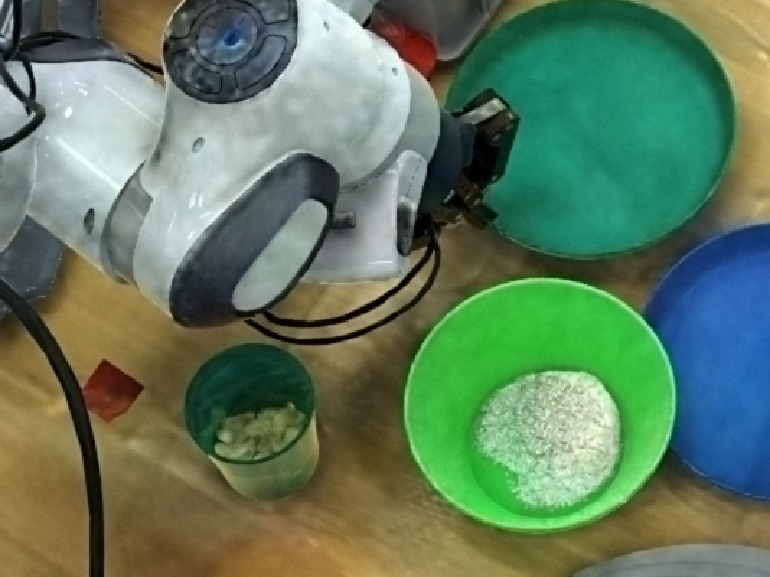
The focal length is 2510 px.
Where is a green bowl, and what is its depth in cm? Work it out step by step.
Pixel: (554, 307)
Edge pixels: (403, 406), (676, 406)
Apparent size = 676 - 403 = 273 px
Actual size ≈ 15.8 cm
Depth = focal length · actual size / apparent size = 2510 · 15.8 / 273 = 145.3 cm
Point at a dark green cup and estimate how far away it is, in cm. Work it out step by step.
Pixel: (247, 371)
Edge pixels: (187, 427), (314, 417)
Apparent size = √((314 - 187)² + (427 - 417)²) = 127 px
Actual size ≈ 7.3 cm
Depth = focal length · actual size / apparent size = 2510 · 7.3 / 127 = 144.3 cm
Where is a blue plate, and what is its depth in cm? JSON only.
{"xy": [759, 375], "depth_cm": 151.9}
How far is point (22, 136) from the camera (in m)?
1.044
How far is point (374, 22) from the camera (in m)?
1.627
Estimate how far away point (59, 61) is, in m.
1.291
